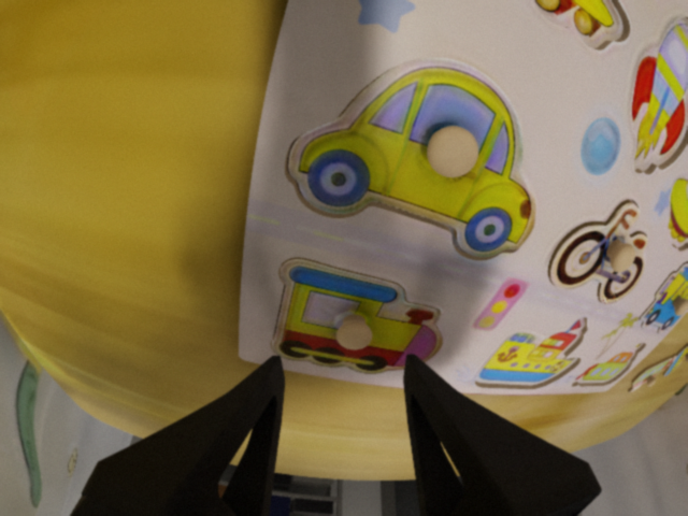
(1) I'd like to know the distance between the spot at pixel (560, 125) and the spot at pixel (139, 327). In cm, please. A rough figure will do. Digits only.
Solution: 18
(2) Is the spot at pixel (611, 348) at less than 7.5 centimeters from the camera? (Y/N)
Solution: N
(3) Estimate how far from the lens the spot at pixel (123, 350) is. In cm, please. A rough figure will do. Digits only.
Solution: 14
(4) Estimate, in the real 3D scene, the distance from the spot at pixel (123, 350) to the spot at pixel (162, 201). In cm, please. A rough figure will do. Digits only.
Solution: 12
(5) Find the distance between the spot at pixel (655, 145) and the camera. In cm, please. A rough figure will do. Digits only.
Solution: 6
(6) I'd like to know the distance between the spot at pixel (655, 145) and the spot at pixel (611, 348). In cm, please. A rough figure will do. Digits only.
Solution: 13
